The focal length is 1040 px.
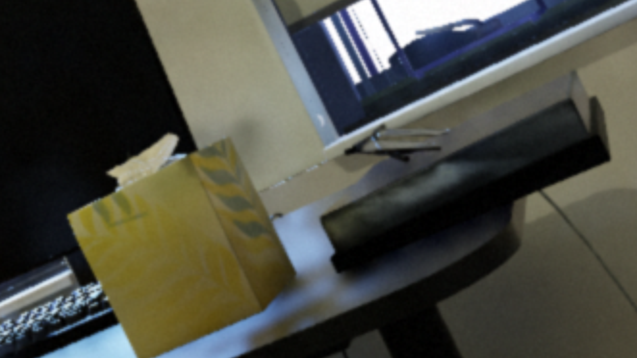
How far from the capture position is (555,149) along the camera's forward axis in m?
0.723

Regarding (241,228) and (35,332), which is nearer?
(241,228)

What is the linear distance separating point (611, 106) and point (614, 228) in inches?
6.63

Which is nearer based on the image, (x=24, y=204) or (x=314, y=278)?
(x=314, y=278)

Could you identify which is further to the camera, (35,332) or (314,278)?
(35,332)

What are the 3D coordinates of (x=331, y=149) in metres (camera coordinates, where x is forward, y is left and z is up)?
(1.534, -0.019, 0.044)

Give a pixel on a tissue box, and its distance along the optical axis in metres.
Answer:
(185,218), 0.775 metres

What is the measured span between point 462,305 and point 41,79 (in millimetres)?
717

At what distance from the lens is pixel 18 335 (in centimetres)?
118.3

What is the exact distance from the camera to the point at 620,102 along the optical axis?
1.456 metres

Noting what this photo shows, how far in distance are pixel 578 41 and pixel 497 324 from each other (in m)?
0.422

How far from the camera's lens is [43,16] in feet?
3.774

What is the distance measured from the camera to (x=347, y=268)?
782 millimetres

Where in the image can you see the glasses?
(403, 149)

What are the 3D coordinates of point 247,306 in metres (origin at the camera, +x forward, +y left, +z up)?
(0.778, 0.053, -0.095)

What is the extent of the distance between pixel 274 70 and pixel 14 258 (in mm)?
507

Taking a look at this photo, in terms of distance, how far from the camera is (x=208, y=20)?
61.59 inches

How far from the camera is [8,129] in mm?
1206

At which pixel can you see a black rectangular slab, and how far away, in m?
(484, 135), 0.750 m

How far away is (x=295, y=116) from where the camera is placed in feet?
5.123
